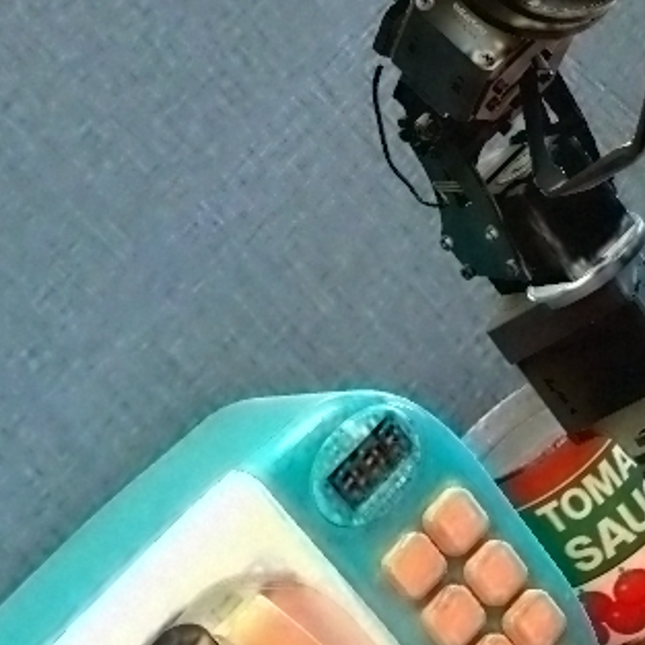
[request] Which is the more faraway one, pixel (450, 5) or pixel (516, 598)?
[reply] Pixel (516, 598).
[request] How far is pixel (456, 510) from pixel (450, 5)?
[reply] 7.5 inches.
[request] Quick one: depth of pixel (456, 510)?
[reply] 29.7 inches.
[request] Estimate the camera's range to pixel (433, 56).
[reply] 25.0 inches.
